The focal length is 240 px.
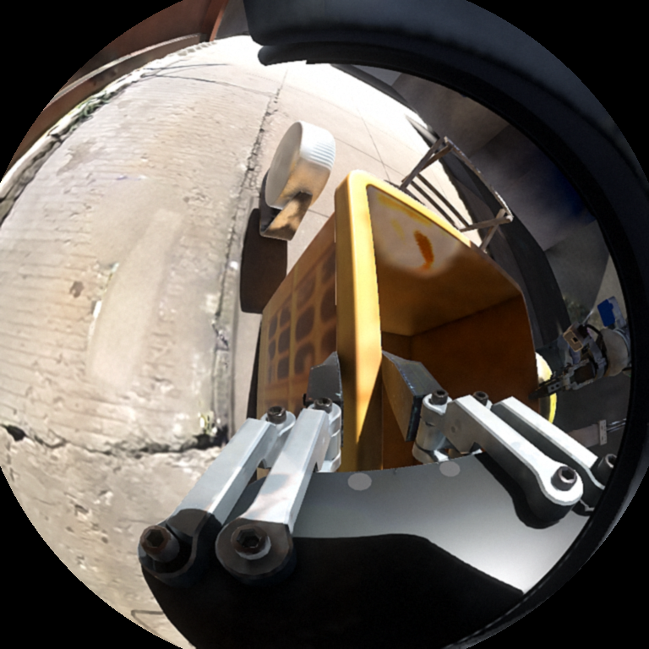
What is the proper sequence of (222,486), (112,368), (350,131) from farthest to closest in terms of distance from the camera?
(350,131)
(112,368)
(222,486)

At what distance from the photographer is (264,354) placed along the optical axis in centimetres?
33.5

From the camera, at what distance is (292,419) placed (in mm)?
62

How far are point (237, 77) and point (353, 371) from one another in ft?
4.347

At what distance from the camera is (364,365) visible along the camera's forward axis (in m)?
0.112

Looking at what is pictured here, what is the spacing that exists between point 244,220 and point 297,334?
32.6 centimetres

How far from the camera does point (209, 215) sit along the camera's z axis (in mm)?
395

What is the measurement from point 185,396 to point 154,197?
0.375 metres

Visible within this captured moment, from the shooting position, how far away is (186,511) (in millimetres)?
25

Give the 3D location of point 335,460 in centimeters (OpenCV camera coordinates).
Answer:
(0.4, 4.2, 6.7)

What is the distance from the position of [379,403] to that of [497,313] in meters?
0.384

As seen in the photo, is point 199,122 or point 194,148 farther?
point 199,122

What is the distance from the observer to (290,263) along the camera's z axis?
1.493ft

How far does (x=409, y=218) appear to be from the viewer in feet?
0.630

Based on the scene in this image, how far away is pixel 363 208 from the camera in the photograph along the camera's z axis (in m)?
0.144

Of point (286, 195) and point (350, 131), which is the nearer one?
point (286, 195)

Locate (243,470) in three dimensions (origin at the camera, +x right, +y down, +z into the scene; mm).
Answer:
(-15, 27, 38)
